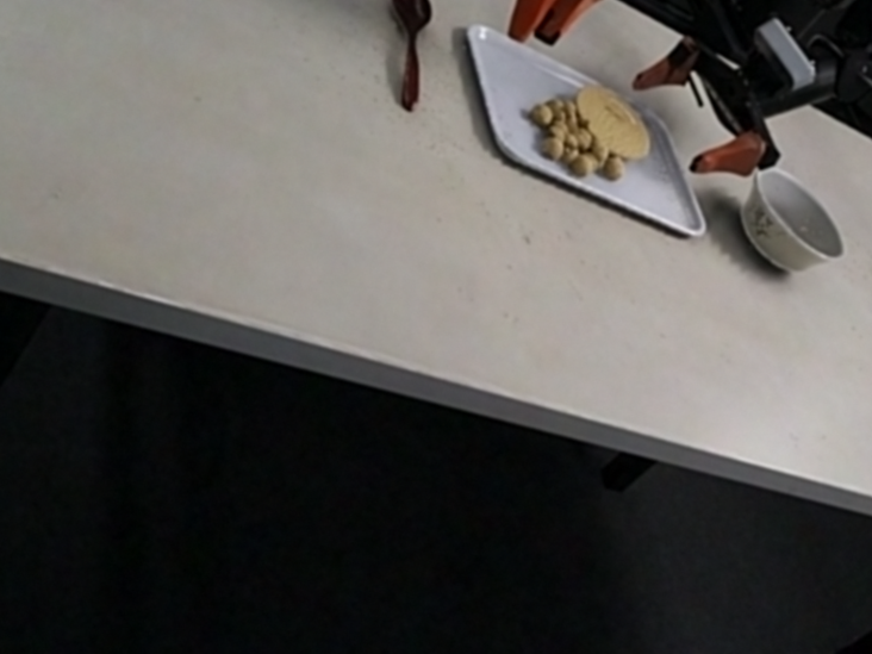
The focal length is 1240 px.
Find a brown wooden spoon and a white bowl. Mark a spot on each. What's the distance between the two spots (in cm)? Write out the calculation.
Brown wooden spoon: at (406, 12), depth ≈ 112.5 cm
White bowl: at (779, 212), depth ≈ 133.5 cm
Offset across the image ≈ 40.6 cm
Depth offset = 133.5 − 112.5 = 21.0 cm
Straight-line distance = √(offset across the image² + depth offset²) = √(40.6² + 21.0²) = 45.7 cm
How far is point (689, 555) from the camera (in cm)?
218.8
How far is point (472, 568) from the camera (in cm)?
183.2
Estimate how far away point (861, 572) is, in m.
2.520
